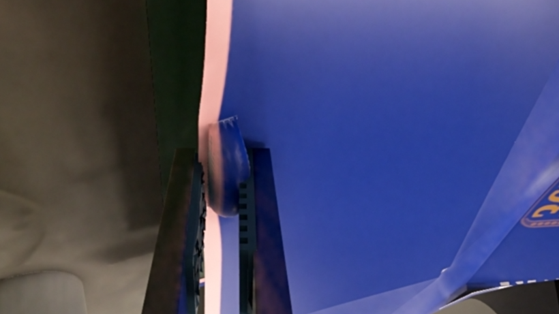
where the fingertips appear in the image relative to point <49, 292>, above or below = above
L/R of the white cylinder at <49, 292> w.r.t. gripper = left
